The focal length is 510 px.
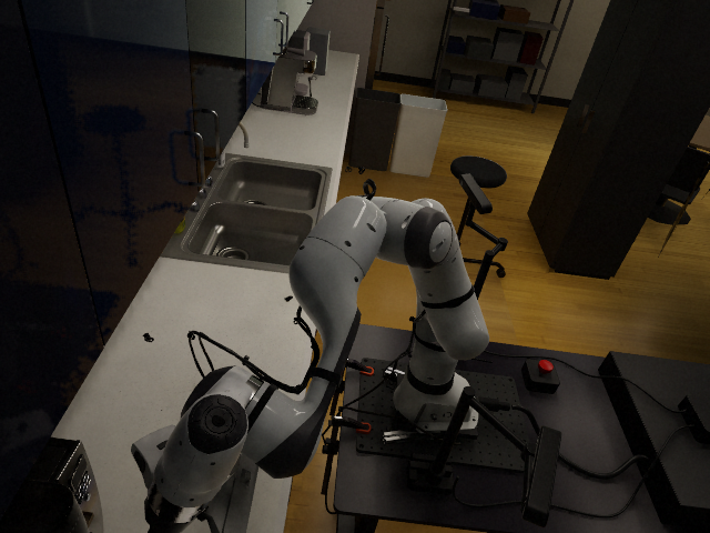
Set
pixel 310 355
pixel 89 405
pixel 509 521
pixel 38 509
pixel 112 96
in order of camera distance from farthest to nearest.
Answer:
pixel 310 355
pixel 89 405
pixel 509 521
pixel 38 509
pixel 112 96

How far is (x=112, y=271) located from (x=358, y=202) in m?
0.361

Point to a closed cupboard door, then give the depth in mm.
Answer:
[263, 56], 1509 mm

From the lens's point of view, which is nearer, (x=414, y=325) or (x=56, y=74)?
(x=56, y=74)

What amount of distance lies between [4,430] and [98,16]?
0.443m

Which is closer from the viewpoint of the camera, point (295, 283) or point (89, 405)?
point (295, 283)

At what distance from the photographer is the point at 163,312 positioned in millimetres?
1539

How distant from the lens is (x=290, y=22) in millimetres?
1939

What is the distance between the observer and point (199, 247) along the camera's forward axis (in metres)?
1.944

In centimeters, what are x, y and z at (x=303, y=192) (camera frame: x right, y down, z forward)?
(-24.7, -35.3, 243.3)

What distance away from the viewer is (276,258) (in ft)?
6.647

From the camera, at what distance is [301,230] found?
2.127 metres

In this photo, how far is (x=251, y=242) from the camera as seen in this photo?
208.7 cm

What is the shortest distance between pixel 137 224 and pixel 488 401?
0.973 meters

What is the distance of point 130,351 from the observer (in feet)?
4.615

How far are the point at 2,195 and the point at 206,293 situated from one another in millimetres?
1206

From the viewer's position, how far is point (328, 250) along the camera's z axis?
741mm

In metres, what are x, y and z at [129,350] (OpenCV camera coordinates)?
(-0.626, 0.232, 1.409)
